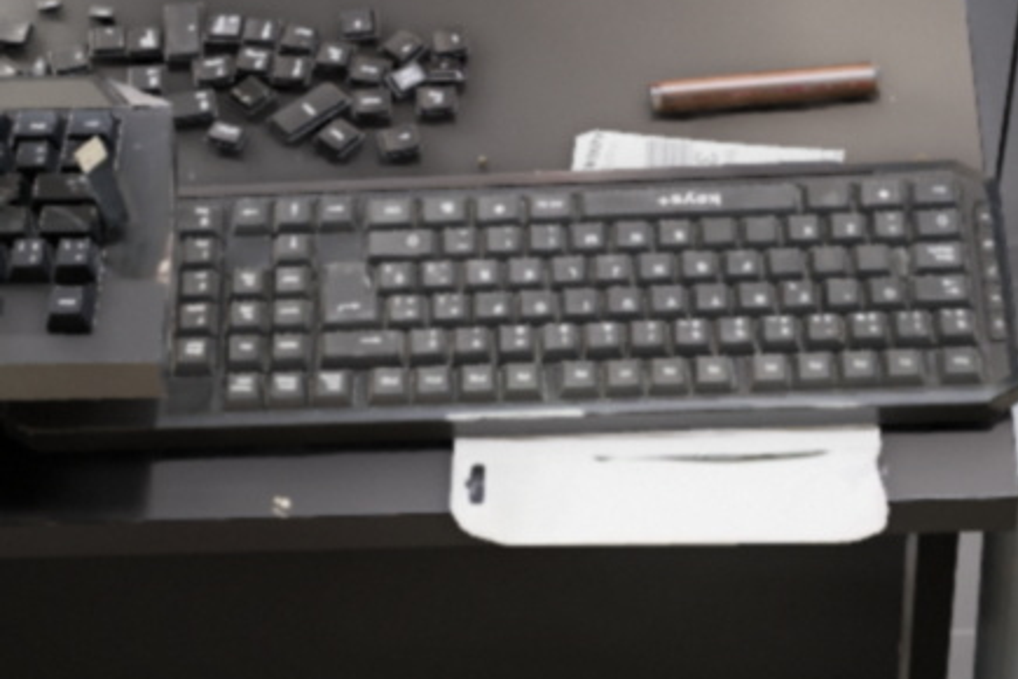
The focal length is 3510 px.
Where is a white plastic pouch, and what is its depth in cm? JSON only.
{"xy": [668, 495], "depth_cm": 146.0}
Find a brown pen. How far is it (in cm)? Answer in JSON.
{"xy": [714, 87], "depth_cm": 159.2}
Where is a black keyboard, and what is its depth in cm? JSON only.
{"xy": [902, 326], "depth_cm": 149.0}
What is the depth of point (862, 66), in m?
1.60
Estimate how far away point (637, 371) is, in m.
1.48
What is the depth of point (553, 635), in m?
1.62
